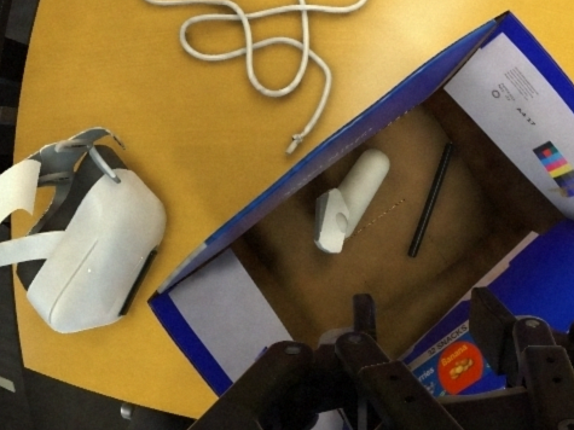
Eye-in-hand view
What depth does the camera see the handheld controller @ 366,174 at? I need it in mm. 369
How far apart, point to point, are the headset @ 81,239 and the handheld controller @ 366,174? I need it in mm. 272
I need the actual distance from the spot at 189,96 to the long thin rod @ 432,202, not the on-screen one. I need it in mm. 280
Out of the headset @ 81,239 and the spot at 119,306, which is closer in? headset @ 81,239
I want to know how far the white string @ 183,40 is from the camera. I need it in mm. 399
